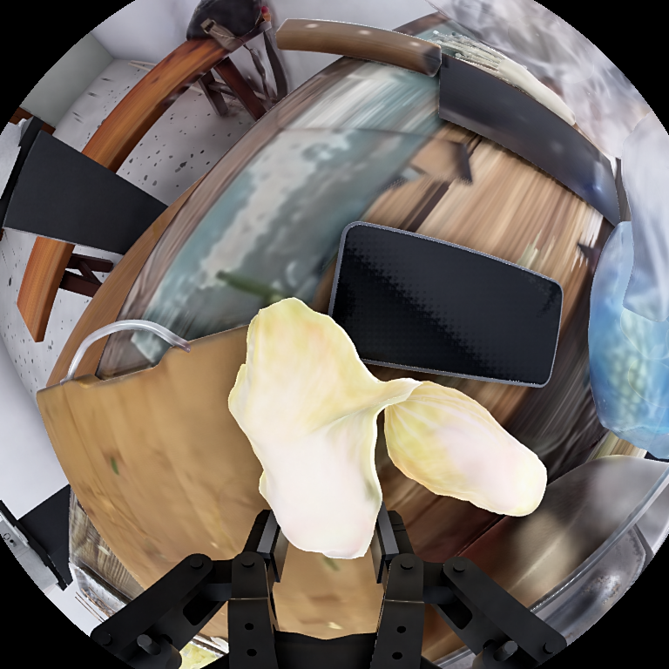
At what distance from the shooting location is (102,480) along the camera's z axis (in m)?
0.125

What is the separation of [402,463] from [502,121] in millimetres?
223

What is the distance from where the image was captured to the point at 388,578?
6.2cm

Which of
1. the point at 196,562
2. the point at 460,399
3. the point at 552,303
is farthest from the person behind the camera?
the point at 552,303

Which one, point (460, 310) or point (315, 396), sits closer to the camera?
point (315, 396)

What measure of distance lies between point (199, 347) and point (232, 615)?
0.366 ft

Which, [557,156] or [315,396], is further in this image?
[557,156]

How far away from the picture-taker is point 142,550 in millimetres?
131

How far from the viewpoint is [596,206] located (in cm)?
12.8

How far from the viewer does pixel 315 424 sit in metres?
0.085

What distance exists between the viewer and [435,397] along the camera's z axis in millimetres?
103

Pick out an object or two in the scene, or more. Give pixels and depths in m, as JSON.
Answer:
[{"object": "phone", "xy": [398, 280], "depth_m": 0.128}, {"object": "bench", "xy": [138, 113], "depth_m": 0.359}, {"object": "cabbage leaf", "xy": [316, 396], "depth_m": 0.087}, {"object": "cleaver", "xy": [563, 152], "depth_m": 0.122}]

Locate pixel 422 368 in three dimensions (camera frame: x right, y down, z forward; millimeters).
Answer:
(45, 18, 131)

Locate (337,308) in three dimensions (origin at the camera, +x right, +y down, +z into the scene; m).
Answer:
(0.001, -0.012, 0.128)

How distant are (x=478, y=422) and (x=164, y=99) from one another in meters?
0.787

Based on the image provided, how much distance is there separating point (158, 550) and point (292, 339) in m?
0.214

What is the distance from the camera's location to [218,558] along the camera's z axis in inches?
5.09

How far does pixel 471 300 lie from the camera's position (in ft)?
0.421
